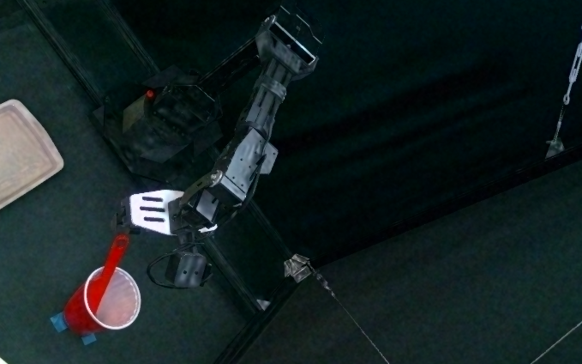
how much further back is the point at [285, 298] compared to the red cup at [123, 303]
Give it in m. Answer in JSON. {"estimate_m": 0.36}
What distance separates the point at [411, 339] from the camera in m? Answer in JSON. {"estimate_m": 1.06}
How far into the scene is the point at [400, 245], counting from the camera in m? Answer in JSON. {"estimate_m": 1.44}
Which is nearer in depth, the point at [478, 278] or the point at [360, 27]? Answer in JSON. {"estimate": "point at [478, 278]"}
Quick one: depth of the point at [369, 191] in m? Answer in JSON. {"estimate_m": 1.49}
